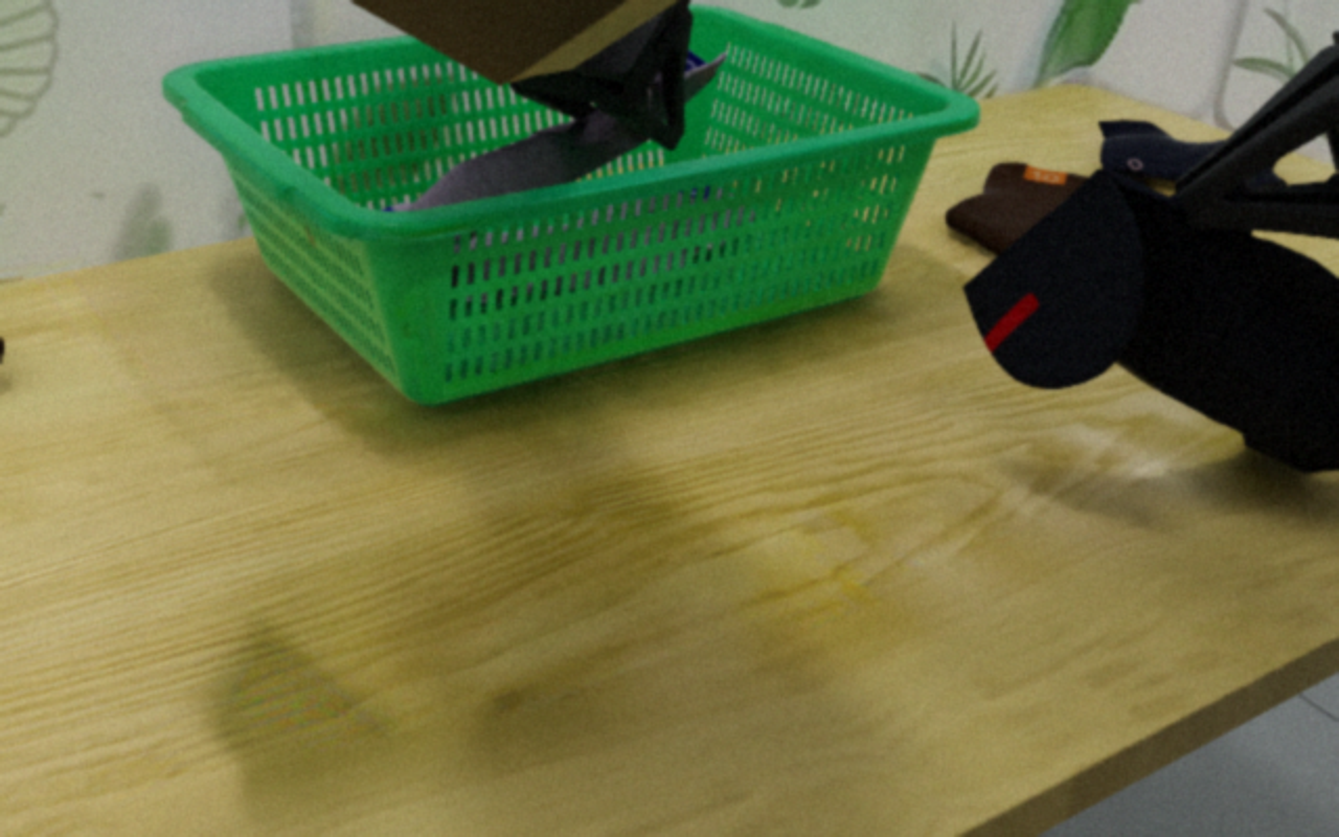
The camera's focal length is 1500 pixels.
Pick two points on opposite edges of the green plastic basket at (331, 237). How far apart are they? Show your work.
True size ≈ 34.9 cm
Opposite edges: (255, 241), (930, 156)
Apparent size = sqrt((930 - 255)^2 + (241 - 156)^2) = 680 px
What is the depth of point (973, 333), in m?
0.785
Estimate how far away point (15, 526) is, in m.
0.598
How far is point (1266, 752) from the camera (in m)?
1.624
